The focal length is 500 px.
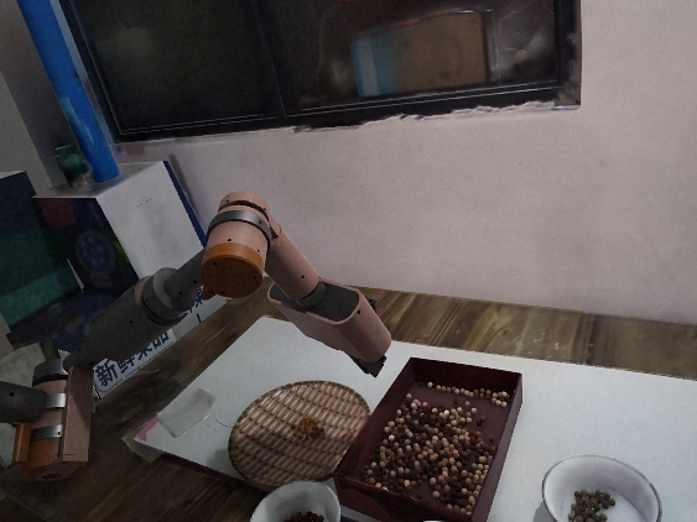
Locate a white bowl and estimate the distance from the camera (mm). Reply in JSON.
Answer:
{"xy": [290, 497], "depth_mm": 660}

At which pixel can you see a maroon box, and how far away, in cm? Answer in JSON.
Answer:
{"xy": [393, 509], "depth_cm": 60.5}

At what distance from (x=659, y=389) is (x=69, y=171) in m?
1.24

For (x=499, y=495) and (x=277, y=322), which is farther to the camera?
(x=277, y=322)

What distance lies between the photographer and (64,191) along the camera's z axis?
3.880ft

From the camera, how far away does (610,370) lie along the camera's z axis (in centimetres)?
77.3

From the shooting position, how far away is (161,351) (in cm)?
115.1

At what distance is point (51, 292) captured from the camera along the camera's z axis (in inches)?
50.01

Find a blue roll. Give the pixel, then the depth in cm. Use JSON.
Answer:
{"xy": [56, 53], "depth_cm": 105.1}

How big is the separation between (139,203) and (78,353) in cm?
63.8

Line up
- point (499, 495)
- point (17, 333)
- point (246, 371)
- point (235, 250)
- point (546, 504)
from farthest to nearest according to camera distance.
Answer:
1. point (17, 333)
2. point (246, 371)
3. point (499, 495)
4. point (546, 504)
5. point (235, 250)

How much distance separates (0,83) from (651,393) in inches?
73.86

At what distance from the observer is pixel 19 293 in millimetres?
1209

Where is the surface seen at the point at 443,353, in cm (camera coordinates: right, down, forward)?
(17.0, 16.4, 90.0)

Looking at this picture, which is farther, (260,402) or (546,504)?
(260,402)

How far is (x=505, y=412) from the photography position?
29.18 inches

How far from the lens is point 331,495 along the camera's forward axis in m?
0.64

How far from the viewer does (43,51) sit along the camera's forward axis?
1.04 meters

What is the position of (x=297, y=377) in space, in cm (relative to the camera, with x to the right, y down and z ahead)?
(-9.0, 20.8, 90.6)

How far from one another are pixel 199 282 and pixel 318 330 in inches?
6.36
